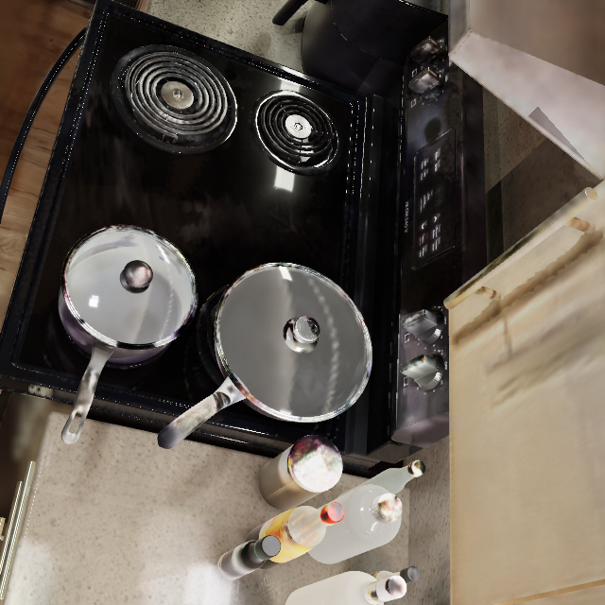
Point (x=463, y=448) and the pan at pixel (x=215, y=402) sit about 0.5m from each other.
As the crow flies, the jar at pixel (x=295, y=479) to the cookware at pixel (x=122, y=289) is 0.4m.
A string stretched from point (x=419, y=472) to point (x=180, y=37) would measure 0.9m.
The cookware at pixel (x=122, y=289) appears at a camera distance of 1.2m.
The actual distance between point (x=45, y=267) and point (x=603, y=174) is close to 0.9m.
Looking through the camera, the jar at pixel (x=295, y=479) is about 1.2m away.
